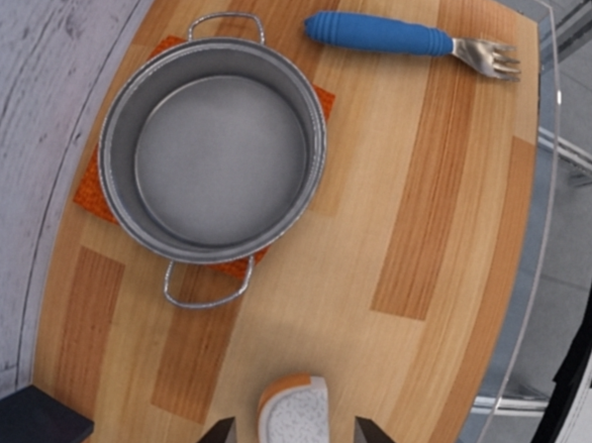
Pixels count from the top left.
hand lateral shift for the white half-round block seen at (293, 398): 1 millimetre to the left
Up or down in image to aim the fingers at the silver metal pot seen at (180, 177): up
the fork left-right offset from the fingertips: 72 millimetres to the right
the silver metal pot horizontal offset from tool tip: 59 millimetres to the left
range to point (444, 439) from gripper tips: 97 millimetres
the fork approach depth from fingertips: 8 millimetres
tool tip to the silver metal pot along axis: 18 millimetres
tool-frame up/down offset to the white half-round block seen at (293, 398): 21 millimetres up
